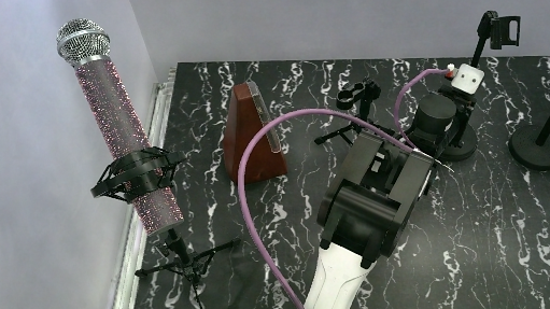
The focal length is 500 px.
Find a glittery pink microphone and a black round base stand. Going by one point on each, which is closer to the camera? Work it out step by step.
Glittery pink microphone: at (110, 92), depth ≈ 49.7 cm
Black round base stand: at (501, 32), depth ≈ 78.6 cm
Compare the depths: 49.7 < 78.6
Closer to the camera: glittery pink microphone
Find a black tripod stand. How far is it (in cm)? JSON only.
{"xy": [372, 92], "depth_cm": 82.8}
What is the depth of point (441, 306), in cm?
82.4
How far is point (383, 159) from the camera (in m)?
0.584
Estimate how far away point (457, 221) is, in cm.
91.4
